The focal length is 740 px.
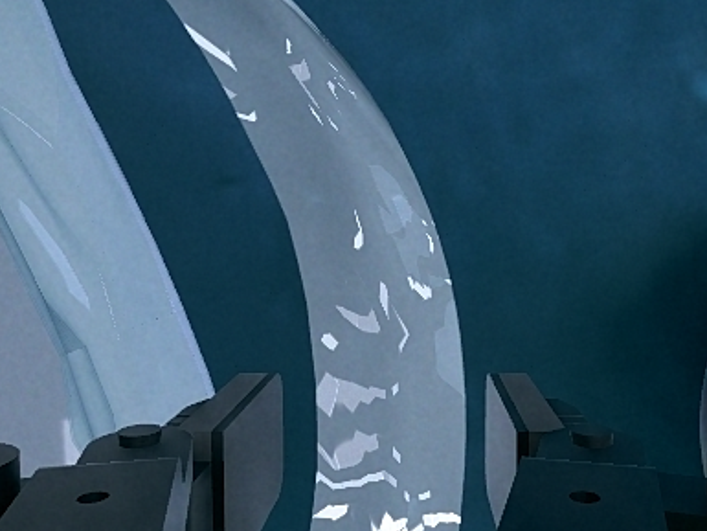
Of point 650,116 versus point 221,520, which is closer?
point 221,520

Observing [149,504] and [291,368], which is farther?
[291,368]

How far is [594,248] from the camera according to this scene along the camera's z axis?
189 mm

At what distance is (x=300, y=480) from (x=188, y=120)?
0.099 m

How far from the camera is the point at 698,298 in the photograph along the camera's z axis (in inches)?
7.38

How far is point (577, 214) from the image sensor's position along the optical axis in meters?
0.188

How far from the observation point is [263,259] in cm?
19.7

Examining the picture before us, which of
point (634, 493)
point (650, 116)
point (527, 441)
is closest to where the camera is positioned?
point (634, 493)

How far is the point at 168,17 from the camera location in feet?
0.633

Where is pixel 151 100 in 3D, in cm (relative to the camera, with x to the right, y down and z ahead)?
(-5.1, -4.3, 19.5)

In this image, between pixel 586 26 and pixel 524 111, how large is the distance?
0.087 feet

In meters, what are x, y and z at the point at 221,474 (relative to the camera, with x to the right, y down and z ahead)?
(-0.017, 0.027, 0.099)

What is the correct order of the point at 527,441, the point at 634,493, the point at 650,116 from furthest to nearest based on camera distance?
1. the point at 650,116
2. the point at 527,441
3. the point at 634,493

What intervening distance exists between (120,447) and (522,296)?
0.408ft

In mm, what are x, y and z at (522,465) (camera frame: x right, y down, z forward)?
(15, 18, 66)

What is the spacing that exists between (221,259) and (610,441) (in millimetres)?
131

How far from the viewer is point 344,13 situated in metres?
0.189

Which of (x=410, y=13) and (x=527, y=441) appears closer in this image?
(x=527, y=441)

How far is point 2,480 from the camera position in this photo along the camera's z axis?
86 mm

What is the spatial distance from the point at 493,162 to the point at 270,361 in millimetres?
78

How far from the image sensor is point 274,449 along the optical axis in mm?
130

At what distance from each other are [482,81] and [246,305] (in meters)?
0.084

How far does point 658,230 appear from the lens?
187mm
